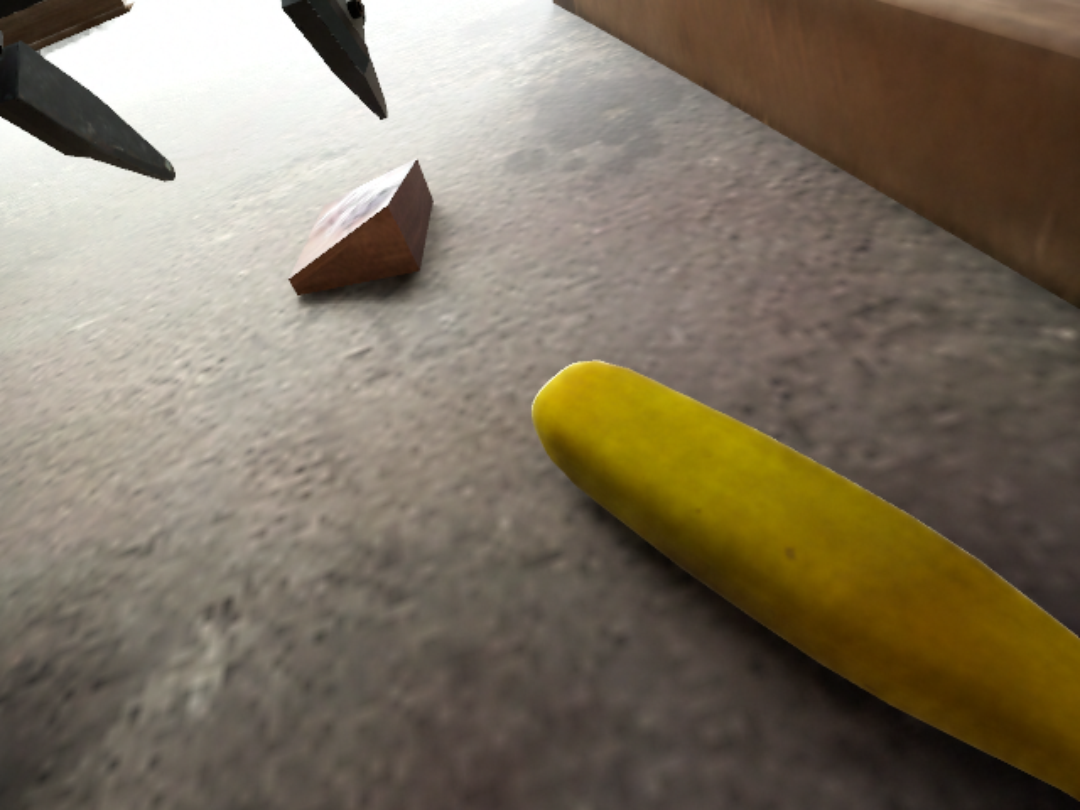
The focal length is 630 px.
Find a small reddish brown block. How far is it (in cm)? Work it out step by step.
Location: (345, 250)
Endpoints: (288, 279), (431, 208)
Size in pixels = sqrt((431 - 288)^2 + (279 - 208)^2) = 160 px
True size ≈ 7.7 cm
Distance from the camera = focal length * true size / size in pixels = 630 * 7.7 / 160 = 30.3 cm
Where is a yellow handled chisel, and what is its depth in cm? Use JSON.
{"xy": [942, 637], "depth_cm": 10.4}
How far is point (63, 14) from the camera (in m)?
1.123
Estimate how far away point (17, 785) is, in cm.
16.6
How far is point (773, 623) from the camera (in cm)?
12.9
